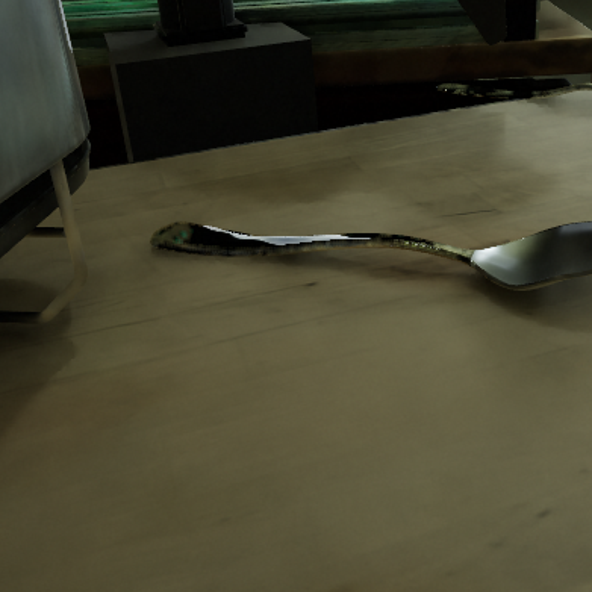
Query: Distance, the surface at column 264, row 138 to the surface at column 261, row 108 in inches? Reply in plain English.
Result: 0.9 in
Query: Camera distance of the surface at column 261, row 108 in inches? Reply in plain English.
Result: It's 21.9 in away.
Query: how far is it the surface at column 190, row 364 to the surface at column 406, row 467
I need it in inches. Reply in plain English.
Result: ~3.0 in
